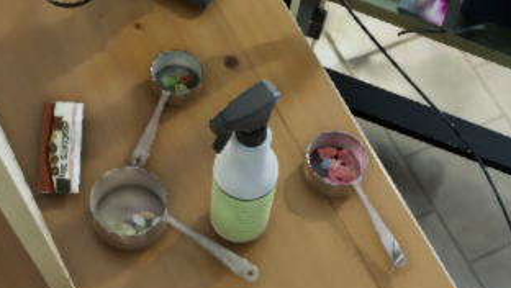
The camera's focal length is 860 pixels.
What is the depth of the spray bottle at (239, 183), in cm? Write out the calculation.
Real size ≈ 6.3 cm
Endpoints: (212, 182), (275, 186)
Size in the image = √((275 - 212)² + (186 - 182)²) = 63 px
Distance from the camera = focal length · real size / size in the image = 860 · 6.3 / 63 = 86.0 cm
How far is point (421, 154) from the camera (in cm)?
209.1
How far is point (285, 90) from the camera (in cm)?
105.7
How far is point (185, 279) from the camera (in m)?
0.949
